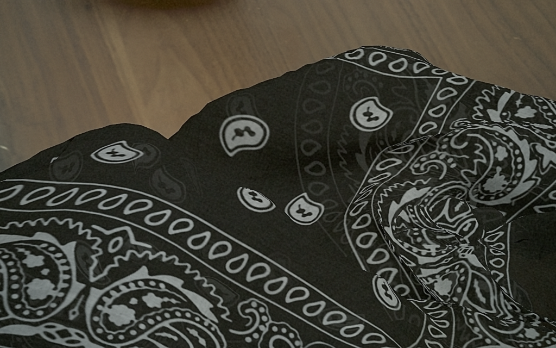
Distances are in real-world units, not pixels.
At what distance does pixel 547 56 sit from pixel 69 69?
0.24 m

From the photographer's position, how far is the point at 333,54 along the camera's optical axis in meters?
1.08

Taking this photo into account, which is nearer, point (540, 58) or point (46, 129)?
point (46, 129)

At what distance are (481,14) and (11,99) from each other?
0.839 ft

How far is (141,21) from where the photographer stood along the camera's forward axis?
1.09m

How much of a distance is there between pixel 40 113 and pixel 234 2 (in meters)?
0.14

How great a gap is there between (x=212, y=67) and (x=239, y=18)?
49 mm

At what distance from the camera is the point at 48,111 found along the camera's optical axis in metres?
1.03

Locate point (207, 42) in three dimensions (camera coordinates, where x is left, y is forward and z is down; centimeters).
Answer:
(3.6, 108.3, -6.7)

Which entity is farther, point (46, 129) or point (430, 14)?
point (430, 14)

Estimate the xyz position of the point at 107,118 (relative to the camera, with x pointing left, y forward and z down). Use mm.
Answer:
(82, 1025, -27)

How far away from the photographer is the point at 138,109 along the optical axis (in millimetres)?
1032

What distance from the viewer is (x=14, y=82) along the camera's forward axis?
1044mm

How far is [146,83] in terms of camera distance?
3.446 ft

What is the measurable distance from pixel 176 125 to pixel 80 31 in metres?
0.09

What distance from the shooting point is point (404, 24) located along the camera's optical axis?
3.632ft

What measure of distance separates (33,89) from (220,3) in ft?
0.41

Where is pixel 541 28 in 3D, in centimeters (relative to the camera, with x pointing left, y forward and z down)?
(-13.7, 111.2, -7.6)

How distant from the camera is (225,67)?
1066 millimetres

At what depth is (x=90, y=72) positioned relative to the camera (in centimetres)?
105.5
